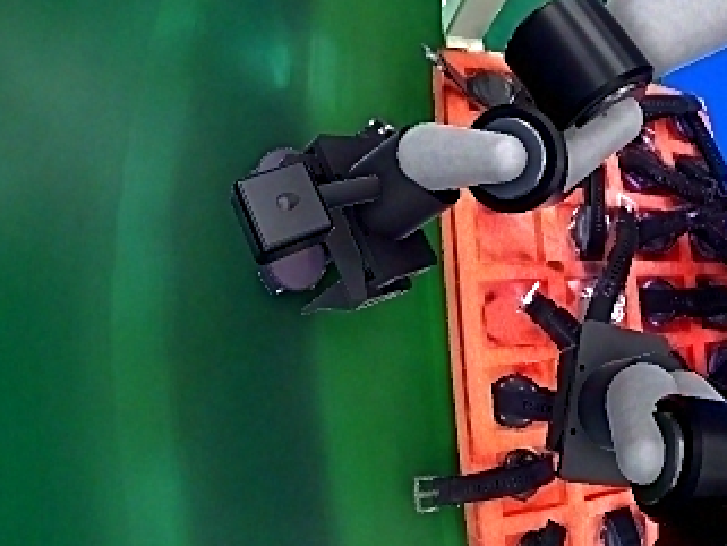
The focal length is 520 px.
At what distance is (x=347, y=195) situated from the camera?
0.278m

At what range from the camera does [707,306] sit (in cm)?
40.7

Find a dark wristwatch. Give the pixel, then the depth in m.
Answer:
(522,408), 0.374 m

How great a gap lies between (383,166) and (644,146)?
0.322m

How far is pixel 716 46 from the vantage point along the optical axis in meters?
0.218

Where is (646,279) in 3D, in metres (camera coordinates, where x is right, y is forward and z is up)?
(0.267, 0.439, -0.007)

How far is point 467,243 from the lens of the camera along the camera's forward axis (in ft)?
1.331

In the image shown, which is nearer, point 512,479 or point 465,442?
point 512,479

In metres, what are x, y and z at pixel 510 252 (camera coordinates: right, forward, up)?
(0.124, 0.426, 0.017)

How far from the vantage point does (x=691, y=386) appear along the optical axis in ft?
0.707

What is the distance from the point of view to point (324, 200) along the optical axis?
0.880 ft

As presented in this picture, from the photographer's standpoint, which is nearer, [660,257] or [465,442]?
[465,442]

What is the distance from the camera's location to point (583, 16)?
21.2 centimetres

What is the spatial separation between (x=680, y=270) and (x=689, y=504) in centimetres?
34.4

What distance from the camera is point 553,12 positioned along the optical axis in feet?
0.709

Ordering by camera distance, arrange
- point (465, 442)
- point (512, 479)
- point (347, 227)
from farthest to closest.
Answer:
1. point (465, 442)
2. point (512, 479)
3. point (347, 227)

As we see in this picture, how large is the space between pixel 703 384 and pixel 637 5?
7.91 inches

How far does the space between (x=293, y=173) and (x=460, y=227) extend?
0.187 m
